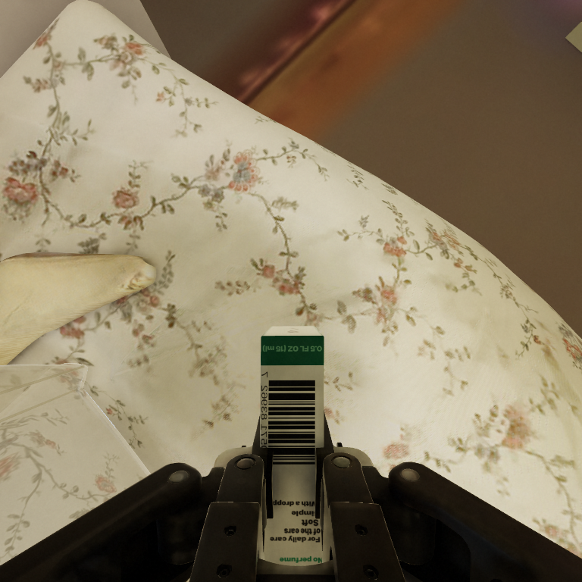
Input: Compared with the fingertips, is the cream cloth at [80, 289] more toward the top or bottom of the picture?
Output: top
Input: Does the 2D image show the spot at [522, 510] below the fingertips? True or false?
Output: true
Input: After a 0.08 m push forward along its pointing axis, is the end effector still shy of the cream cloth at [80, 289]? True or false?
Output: true
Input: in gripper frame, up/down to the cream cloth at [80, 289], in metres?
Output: 0.052 m up
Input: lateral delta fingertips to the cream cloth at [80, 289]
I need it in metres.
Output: 0.190 m to the left
